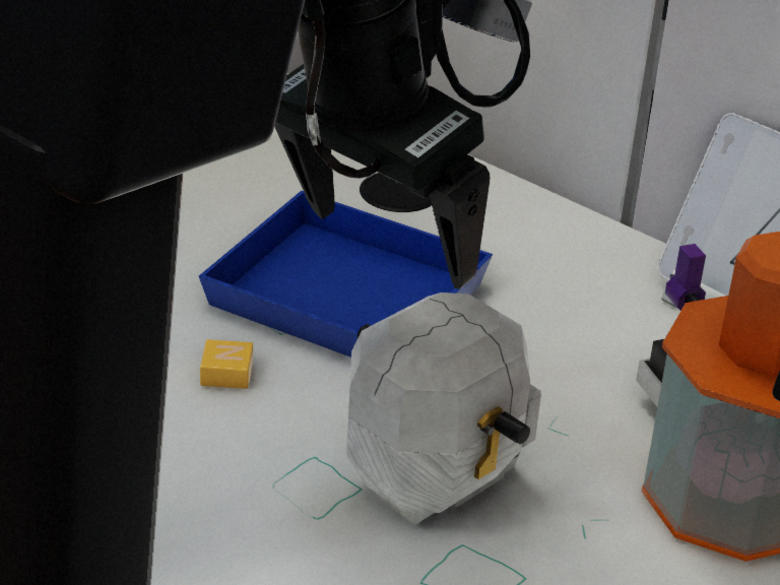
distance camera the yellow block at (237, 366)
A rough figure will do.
106cm

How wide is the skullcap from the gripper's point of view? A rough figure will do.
10cm

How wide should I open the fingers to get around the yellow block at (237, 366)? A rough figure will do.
3cm

